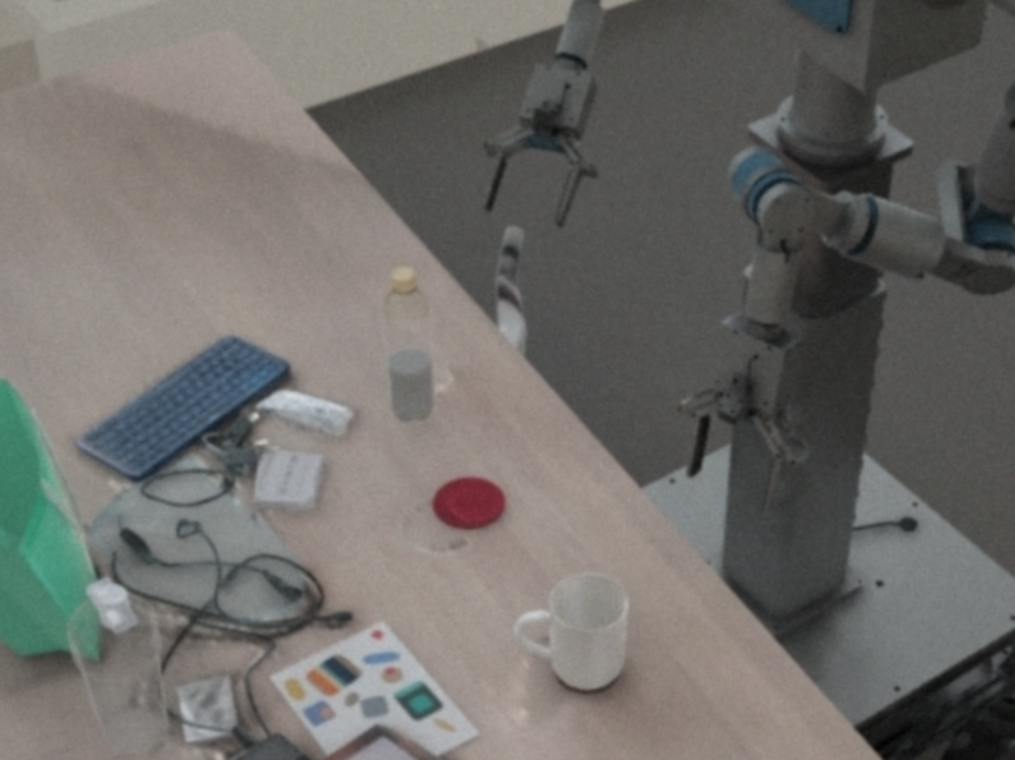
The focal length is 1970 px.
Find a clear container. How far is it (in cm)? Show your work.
Position in the image: (119, 659)
Endpoints: (82, 674), (162, 654)
Apparent span = √((162 − 82)² + (674 − 654)²) = 82 px
Actual span ≈ 8.5 cm
Distance from the camera = focal length × actual span / apparent span = 1970 × 8.5 / 82 = 204.2 cm
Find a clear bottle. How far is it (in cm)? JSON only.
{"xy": [411, 310], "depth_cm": 238.6}
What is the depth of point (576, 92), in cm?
261.5
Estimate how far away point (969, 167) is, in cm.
223.3
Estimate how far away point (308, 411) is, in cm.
250.5
